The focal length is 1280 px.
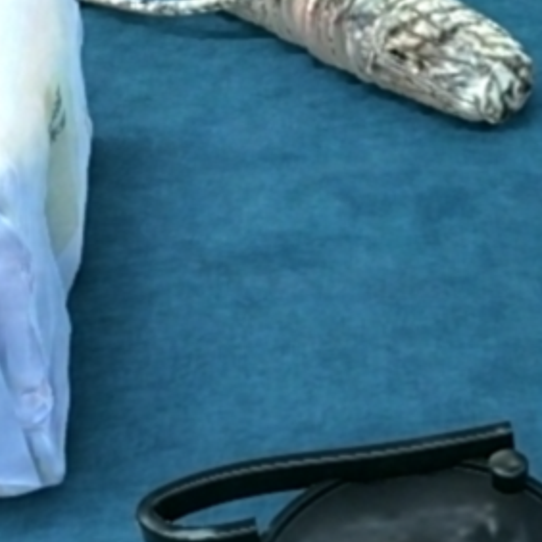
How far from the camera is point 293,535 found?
28.9cm

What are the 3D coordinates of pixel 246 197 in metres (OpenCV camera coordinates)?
(-0.009, -0.029, 0.494)

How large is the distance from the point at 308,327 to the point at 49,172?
106 mm

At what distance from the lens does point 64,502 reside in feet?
1.237

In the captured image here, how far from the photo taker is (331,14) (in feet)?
1.764

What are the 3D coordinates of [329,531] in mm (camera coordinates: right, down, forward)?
(13, 59, 288)

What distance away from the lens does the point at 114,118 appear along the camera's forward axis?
56.3 cm

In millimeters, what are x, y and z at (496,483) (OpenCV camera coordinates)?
(51, 48, 287)

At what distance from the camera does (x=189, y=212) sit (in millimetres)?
492

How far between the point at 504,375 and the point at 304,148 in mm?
162

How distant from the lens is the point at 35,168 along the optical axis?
15.04 inches

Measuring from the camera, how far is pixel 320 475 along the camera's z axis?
29.8cm

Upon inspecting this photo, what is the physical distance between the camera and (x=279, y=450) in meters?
0.379

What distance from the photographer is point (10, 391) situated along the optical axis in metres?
0.359
